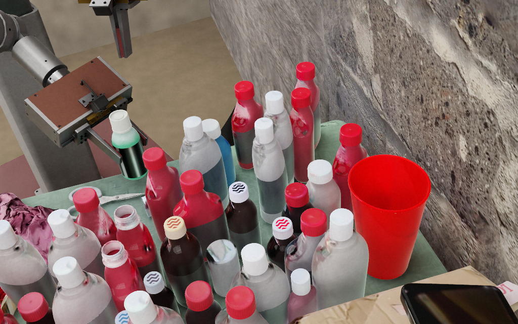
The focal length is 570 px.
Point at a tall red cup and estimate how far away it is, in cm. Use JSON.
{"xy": [382, 219], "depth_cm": 68.9}
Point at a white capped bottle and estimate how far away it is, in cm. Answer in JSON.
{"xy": [271, 167], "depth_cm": 79.6}
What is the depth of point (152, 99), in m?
2.47
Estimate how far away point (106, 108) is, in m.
0.90
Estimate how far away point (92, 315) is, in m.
0.66
